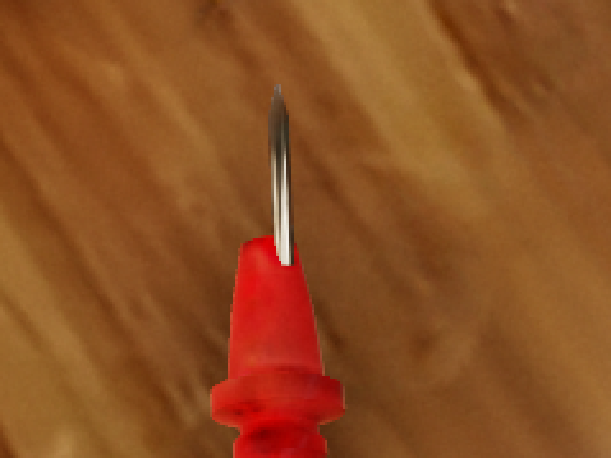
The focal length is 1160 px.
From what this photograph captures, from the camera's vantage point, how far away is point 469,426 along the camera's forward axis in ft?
0.43

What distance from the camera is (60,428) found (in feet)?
0.43

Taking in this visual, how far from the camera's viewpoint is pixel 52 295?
0.439ft

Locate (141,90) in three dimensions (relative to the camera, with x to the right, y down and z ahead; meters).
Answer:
(-0.019, -0.016, 0.139)

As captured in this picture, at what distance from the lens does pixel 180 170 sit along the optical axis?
13.7cm

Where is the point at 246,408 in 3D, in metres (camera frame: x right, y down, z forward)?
(-0.005, 0.015, 0.095)

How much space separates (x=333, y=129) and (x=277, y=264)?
0.04 m

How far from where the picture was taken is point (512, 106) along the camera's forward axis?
0.14m

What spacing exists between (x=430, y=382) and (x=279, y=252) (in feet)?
0.13

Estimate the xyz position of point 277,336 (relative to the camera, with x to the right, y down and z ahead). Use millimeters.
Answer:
(-2, 9, 97)

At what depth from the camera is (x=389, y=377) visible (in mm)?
133

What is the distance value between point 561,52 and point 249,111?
0.04 meters

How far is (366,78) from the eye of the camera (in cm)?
14.0

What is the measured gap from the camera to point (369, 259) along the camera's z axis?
0.445ft

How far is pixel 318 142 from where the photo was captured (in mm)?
138
